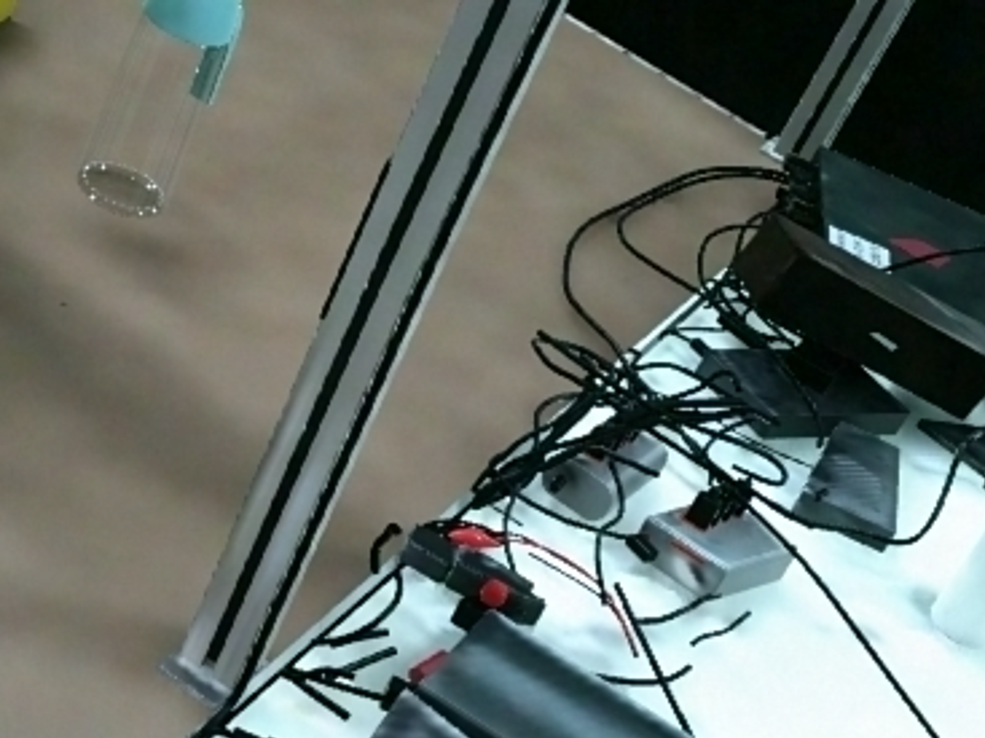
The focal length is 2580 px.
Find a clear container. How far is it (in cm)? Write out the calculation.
Location: (170, 108)
Opposite edges: (110, 81), (200, 120)
Size in the image = sqrt((200 - 110)**2 + (120 - 81)**2) = 98 px
Physical size ~ 7.2 cm
Depth = focal length * physical size / size in the image = 2580 * 7.2 / 98 = 189.6 cm
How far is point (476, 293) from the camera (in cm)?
203.2
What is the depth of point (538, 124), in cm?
231.7
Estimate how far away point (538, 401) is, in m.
1.94
